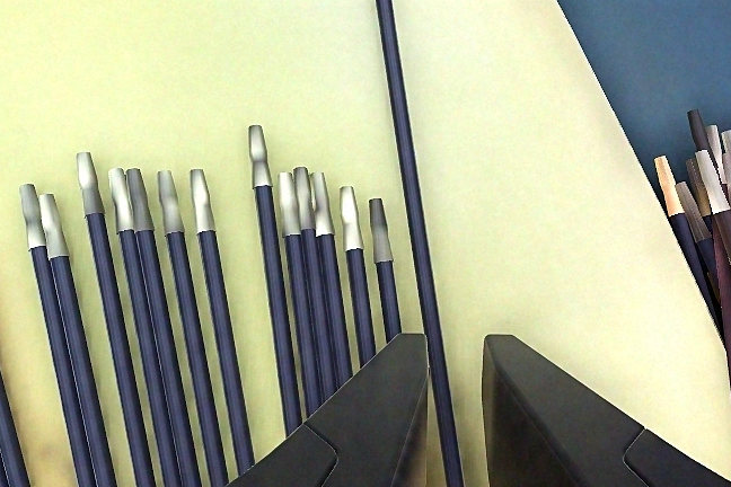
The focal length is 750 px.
tool tip to the thin dark stick at (406, 167), distance please
0.034 metres
remaining TCP advance to the spot at pixel (416, 188)?
0.020 metres
State the lateral offset of the pale-tipped navy rod at (260, 160) with respect to the gripper tips.
0.031 metres to the left
Along the approach vector, what's the offset from the TCP to the spot at pixel (137, 254)?
0.012 metres
Along the approach vector, what's the offset from the TCP to the pale-tipped navy rod at (260, 160)?
0.021 metres
teleop check: sideways distance from claw to the spot at pixel (551, 126)?
0.017 metres to the right
Gripper vs the spot at pixel (551, 126) in the camera picture: move up or move down to point straight at it?
up
